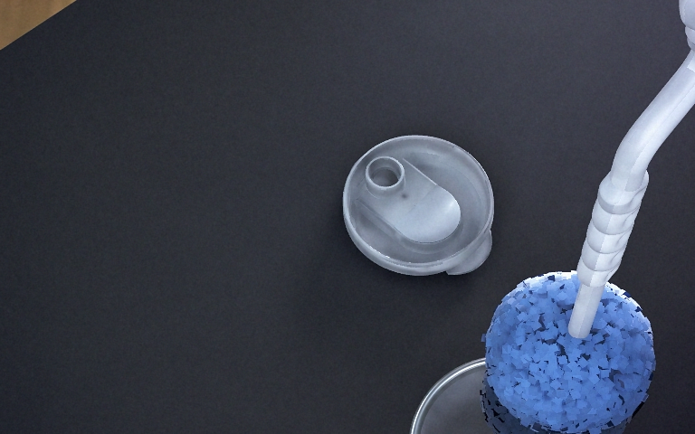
Input: What's the straight distance from the plastic mug lid seen at (412,203) over to the cleaning brush seen at (556,376)? Measure in inches. Digits only.
Output: 11.6
Input: How far does the camera sit from the surface at (555,246)? Measure in inches. Digits only.
Output: 27.6
Input: Who is nearer to the camera, the plastic mug lid seen at (412,203) or the cleaning brush seen at (556,376)?
Output: cleaning brush
Input: Quick check: how far is the surface at (411,143) from the surface at (414,267)? Measure in inches. Digits only.
Output: 3.3
Input: In terms of depth, which comes first from the camera: the surface at (414,267) or the surface at (190,43)?
Output: surface at (414,267)
Input: Estimate the true distance between the surface at (190,43) and the surface at (181,281). Measure in inches. Digits only.
Output: 6.7
